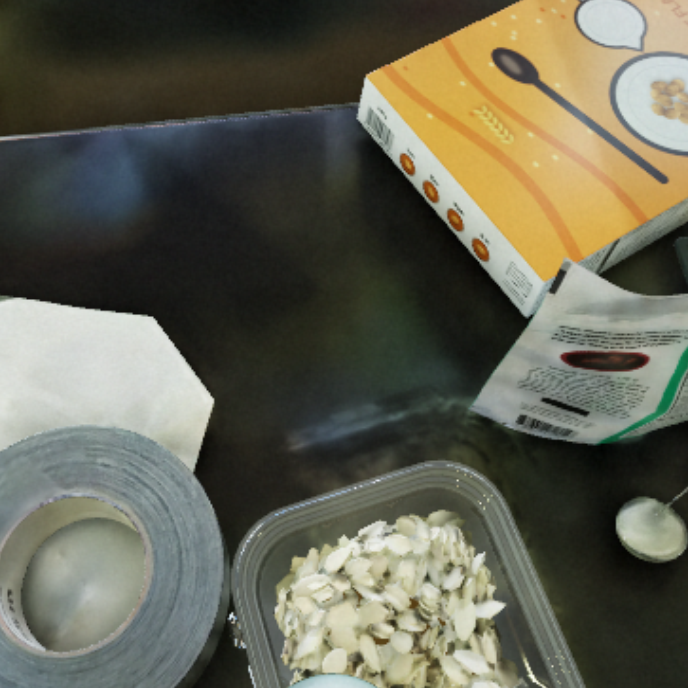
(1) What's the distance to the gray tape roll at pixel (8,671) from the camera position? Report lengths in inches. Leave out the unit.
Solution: 16.2
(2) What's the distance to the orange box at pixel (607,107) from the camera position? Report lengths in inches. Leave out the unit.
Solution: 22.4
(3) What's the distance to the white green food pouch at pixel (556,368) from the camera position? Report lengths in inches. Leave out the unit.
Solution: 16.7
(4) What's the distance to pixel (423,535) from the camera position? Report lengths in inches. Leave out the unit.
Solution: 17.3
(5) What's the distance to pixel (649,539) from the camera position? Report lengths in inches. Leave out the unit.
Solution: 18.8
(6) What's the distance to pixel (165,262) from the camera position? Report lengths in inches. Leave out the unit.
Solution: 22.2
